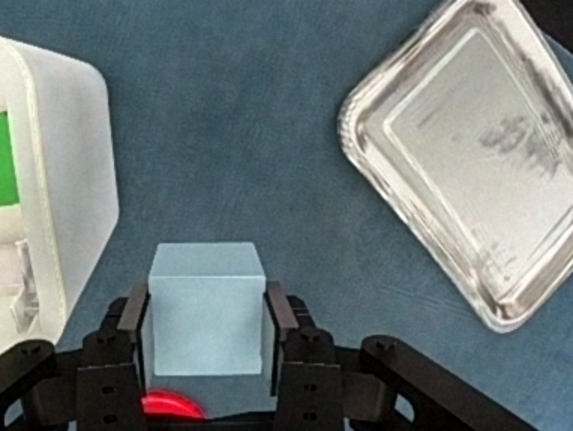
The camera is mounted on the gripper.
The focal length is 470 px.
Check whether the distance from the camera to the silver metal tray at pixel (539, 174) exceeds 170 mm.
yep

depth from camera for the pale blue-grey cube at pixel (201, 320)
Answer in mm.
142 mm

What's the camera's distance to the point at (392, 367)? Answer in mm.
102 mm

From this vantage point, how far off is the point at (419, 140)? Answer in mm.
350 mm

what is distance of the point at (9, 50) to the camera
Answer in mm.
142 mm

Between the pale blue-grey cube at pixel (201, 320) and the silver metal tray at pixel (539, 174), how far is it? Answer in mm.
349 mm

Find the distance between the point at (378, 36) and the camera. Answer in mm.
327 mm

